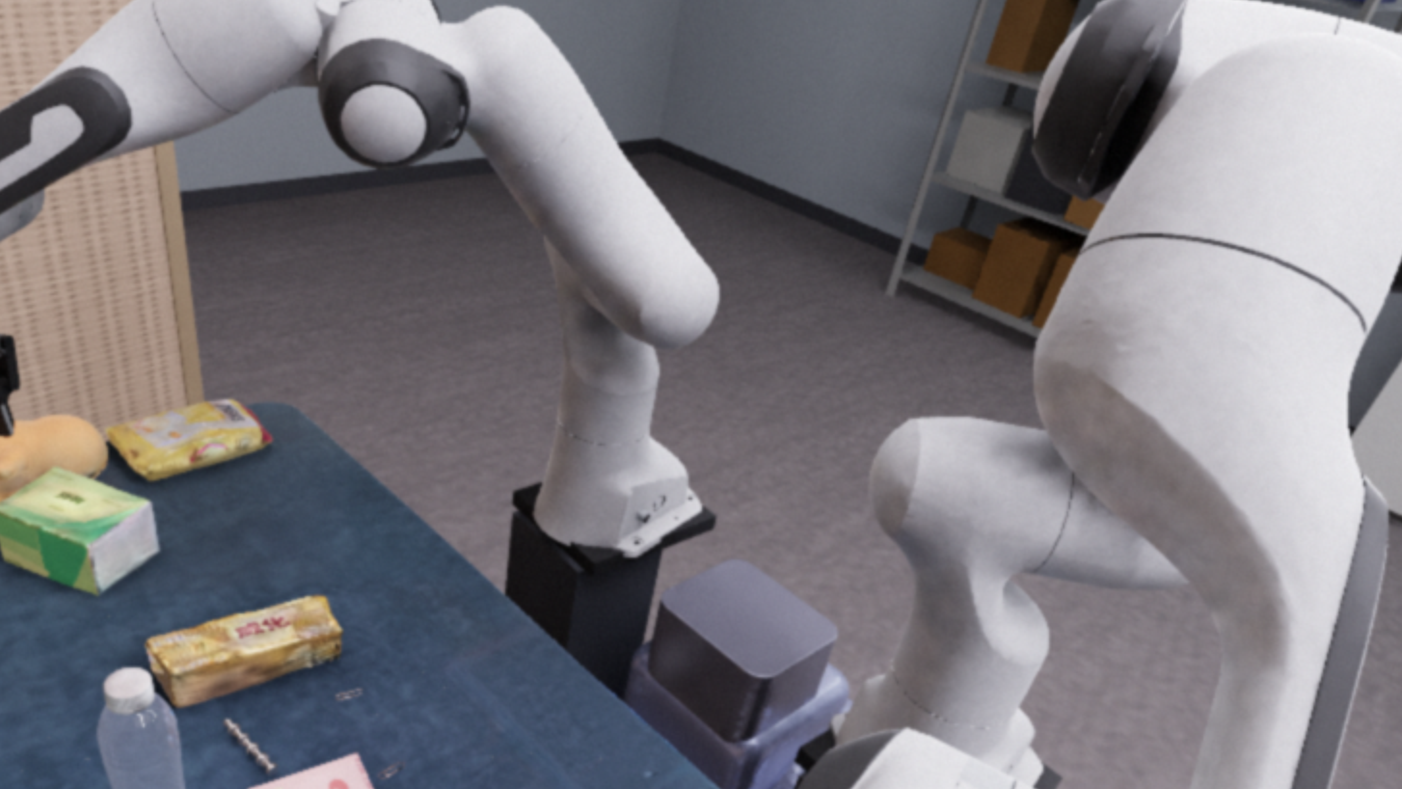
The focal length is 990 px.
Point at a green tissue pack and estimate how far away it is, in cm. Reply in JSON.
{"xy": [49, 525], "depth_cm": 103.0}
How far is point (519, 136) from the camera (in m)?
0.87
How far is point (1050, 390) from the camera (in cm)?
41.1
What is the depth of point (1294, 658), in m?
0.35
